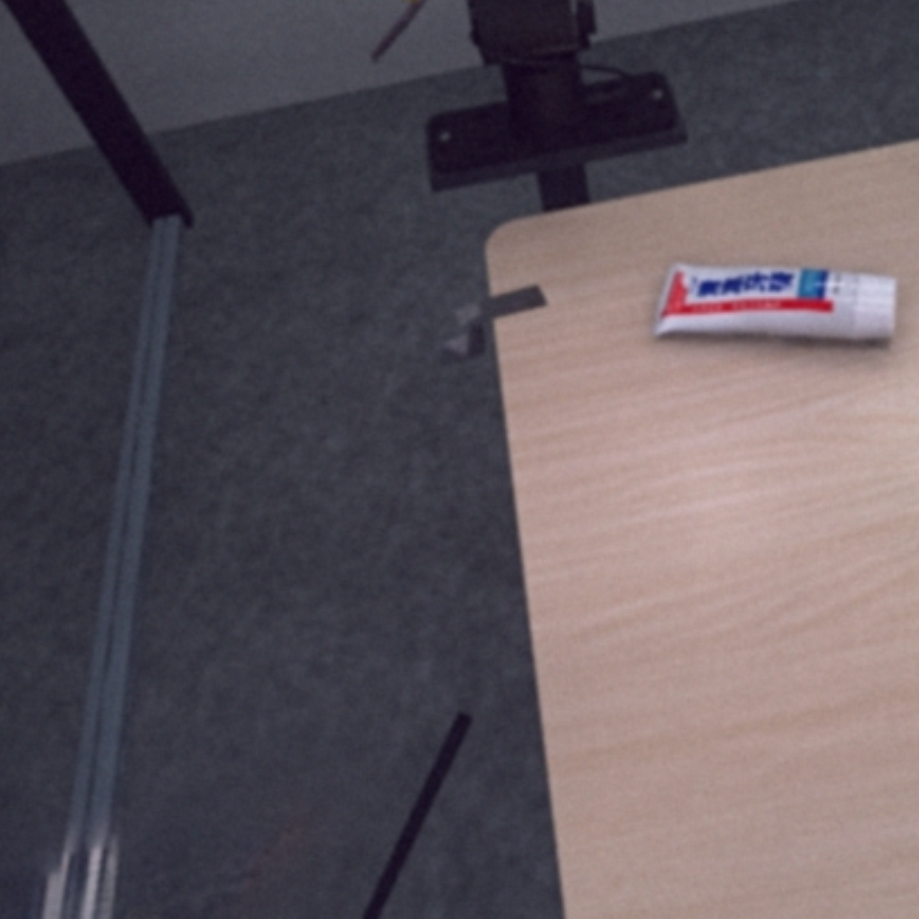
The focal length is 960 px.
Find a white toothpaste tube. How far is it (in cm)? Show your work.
Pixel: (780, 308)
Opposite edges: (660, 299), (896, 302)
Size in the image = sqrt((896 - 660)^2 + (302 - 299)^2) = 236 px
Actual size ≈ 15.2 cm
Distance = focal length * actual size / size in the image = 960 * 15.2 / 236 = 61.8 cm
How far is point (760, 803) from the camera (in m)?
0.46
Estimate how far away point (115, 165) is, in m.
1.89
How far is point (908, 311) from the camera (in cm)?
63.1
